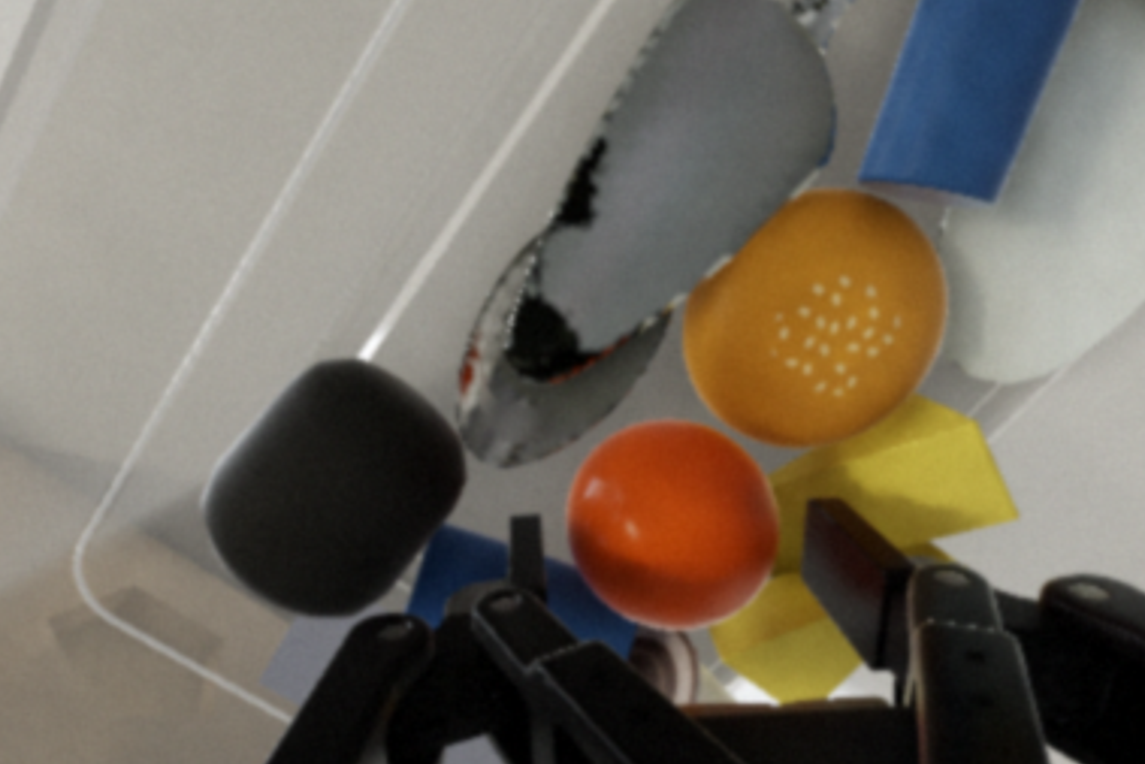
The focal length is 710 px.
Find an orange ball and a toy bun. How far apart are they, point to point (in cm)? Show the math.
Orange ball: pixel (641, 545), depth: about 14.9 cm
Toy bun: pixel (838, 357), depth: about 16.3 cm
Offset across the image: about 6.3 cm
Depth offset = 16.3 - 14.9 = 1.4 cm
Total distance = sqrt(offset across the image^2 + depth offset^2) = sqrt(6.3^2 + 1.4^2) = 6.5 cm
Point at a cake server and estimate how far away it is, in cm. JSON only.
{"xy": [651, 182], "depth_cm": 15.2}
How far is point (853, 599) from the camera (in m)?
0.14
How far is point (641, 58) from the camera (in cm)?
14.2
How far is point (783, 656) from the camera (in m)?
0.18
